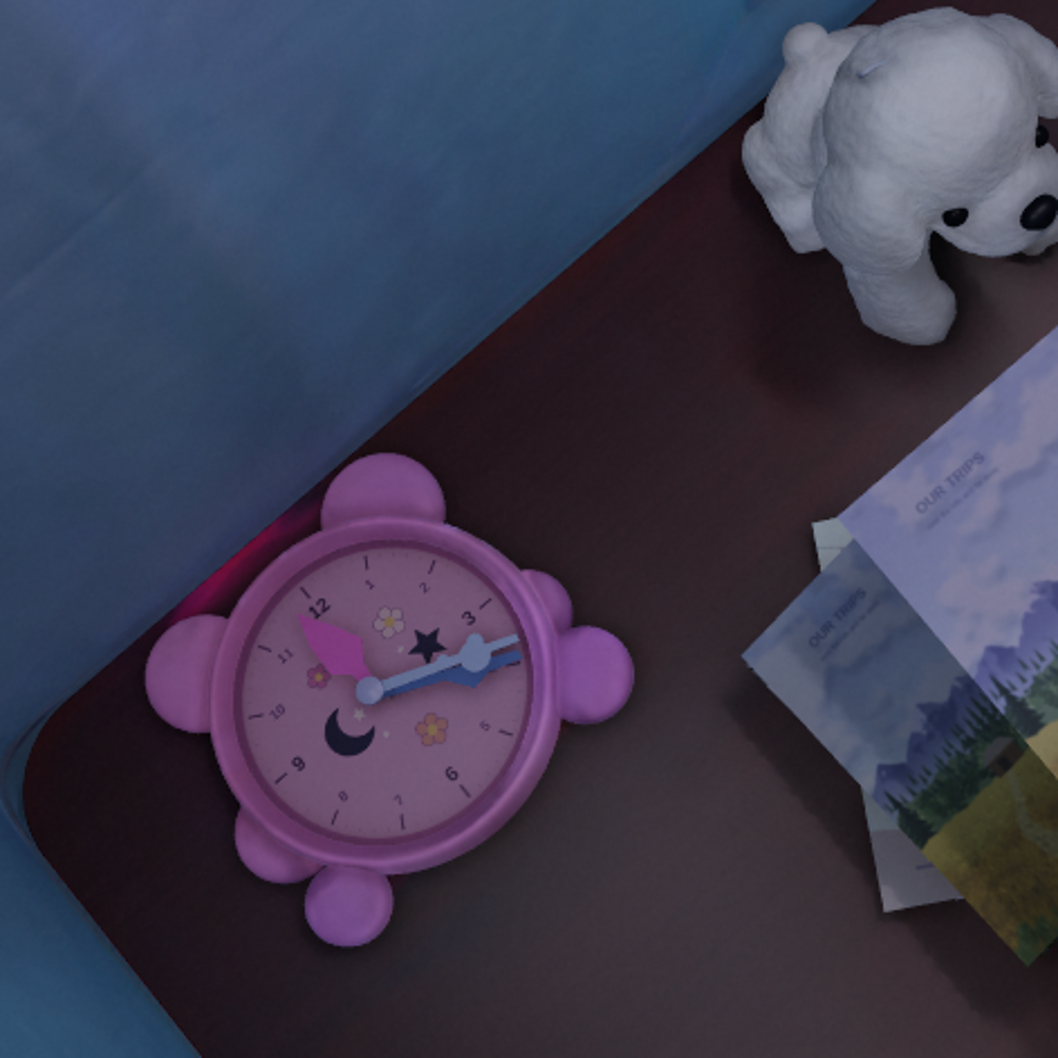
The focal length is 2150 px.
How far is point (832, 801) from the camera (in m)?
1.00
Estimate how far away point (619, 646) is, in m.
1.02
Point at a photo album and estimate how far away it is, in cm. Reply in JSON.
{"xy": [1041, 541], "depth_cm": 85.8}
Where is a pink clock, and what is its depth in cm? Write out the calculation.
Pixel: (330, 669)
Opposite edges: (235, 825), (507, 558)
Span in the image = √((507 - 235)² + (825 - 558)²) = 381 px
Real span ≈ 17.8 cm
Depth = focal length · real span / span in the image = 2150 · 17.8 / 381 = 100.4 cm
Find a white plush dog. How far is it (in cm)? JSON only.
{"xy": [947, 140], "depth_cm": 89.2}
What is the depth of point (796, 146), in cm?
102.9
